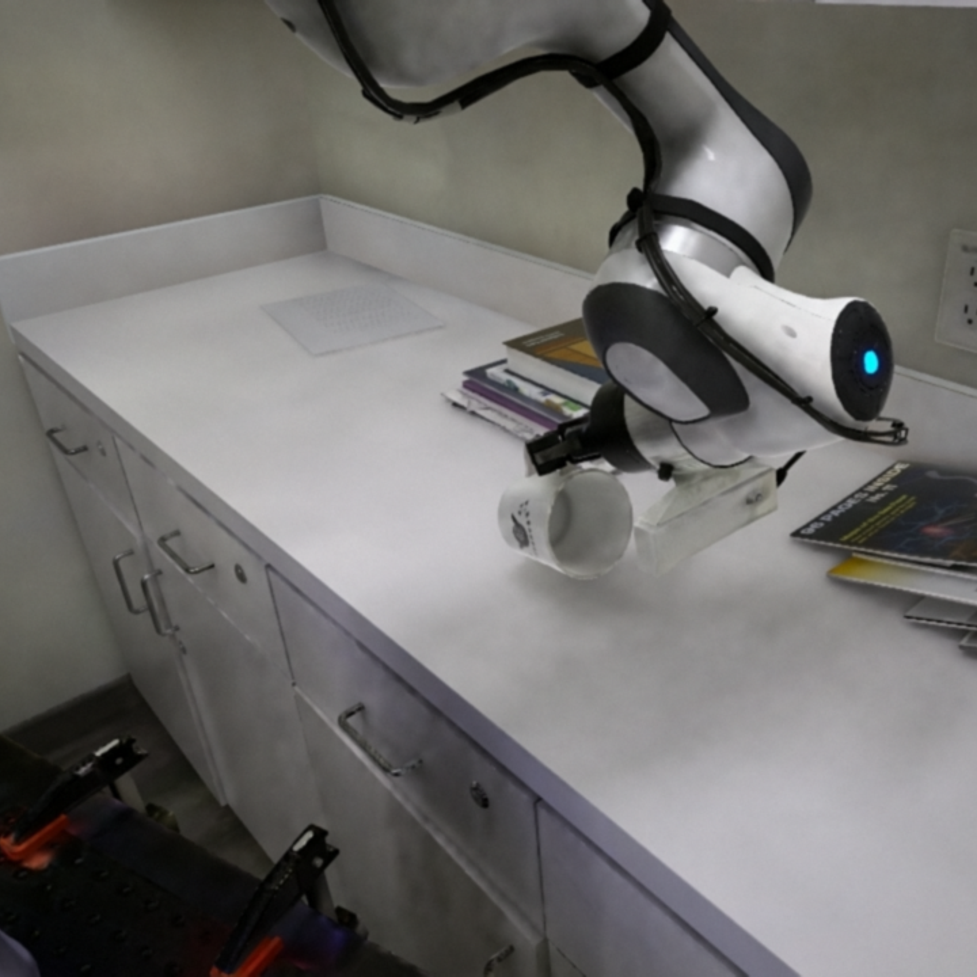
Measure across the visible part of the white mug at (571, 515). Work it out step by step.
Actual size ~ 11.9 cm
Edges: (506, 487), (629, 541)
Apparent size = sqrt((629 - 506)**2 + (541 - 487)**2) = 134 px
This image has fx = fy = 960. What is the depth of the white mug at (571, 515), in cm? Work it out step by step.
Depth = focal length * actual size / apparent size = 960 * 11.9 / 134 = 85.3 cm
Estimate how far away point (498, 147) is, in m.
1.43
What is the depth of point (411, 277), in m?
1.71
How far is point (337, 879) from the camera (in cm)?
127.1
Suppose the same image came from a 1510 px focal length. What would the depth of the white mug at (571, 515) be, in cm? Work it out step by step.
Depth = focal length * actual size / apparent size = 1510 * 11.9 / 134 = 134.1 cm
